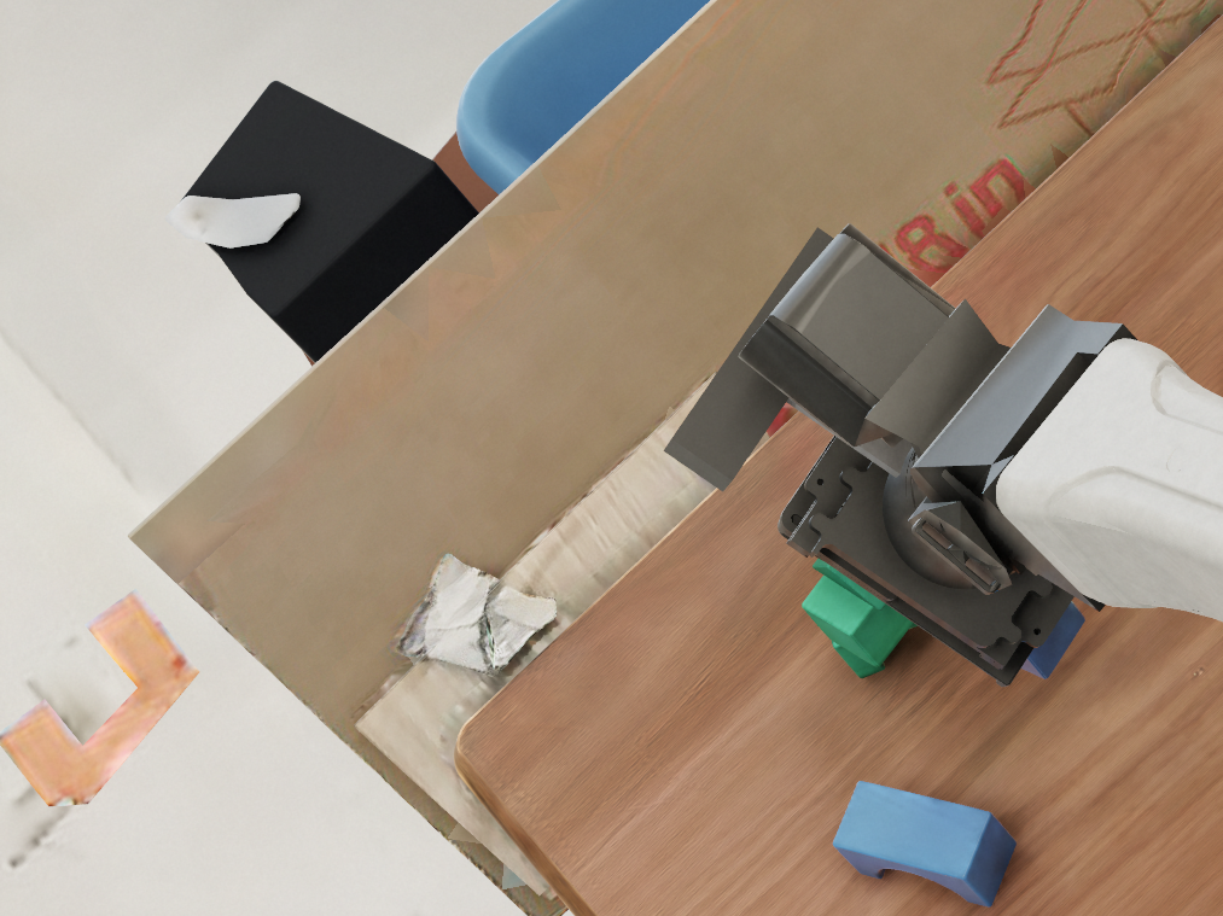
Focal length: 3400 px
Based on the photo, the length of the blue arch block at (878, 811) is estimated at 0.07 m.
From the lens, the crumpled wrapper at (477, 637) is about 1.45 m away.
The real width of the blue arch block at (878, 811) is roughly 0.03 m.
